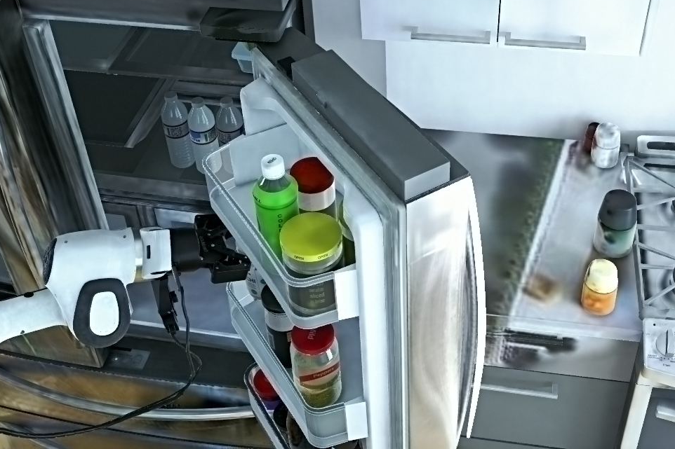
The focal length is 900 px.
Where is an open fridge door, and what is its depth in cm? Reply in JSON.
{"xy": [393, 356], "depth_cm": 132.7}
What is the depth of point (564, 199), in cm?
230.2
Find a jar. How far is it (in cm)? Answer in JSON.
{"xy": [622, 218], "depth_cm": 206.2}
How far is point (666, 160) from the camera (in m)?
2.357
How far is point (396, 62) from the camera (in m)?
2.431
